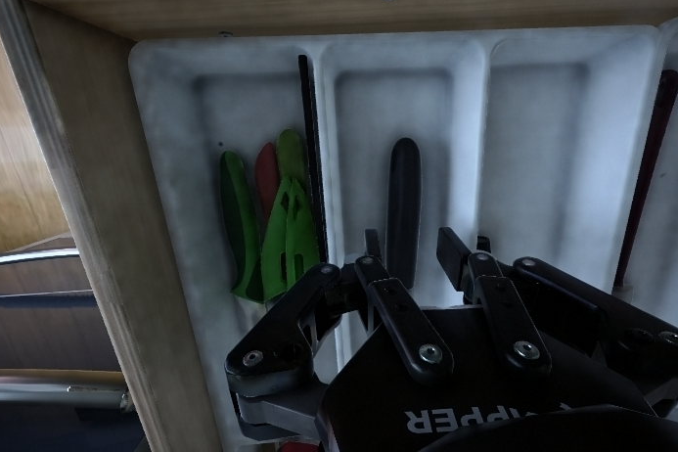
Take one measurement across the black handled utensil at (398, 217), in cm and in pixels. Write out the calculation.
Real size ≈ 2.4 cm
Opposite edges: (386, 217), (420, 219)
Apparent size = √((420 - 386)² + (219 - 217)²) = 34 px
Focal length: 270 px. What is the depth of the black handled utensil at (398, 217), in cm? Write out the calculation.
Depth = focal length × real size / apparent size = 270 × 2.4 / 34 = 19.1 cm
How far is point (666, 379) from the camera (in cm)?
7.8
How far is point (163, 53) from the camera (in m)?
0.146
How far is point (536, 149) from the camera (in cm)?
20.5
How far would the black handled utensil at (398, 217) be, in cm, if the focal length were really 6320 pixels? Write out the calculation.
Depth = focal length × real size / apparent size = 6320 × 2.4 / 34 = 446.1 cm
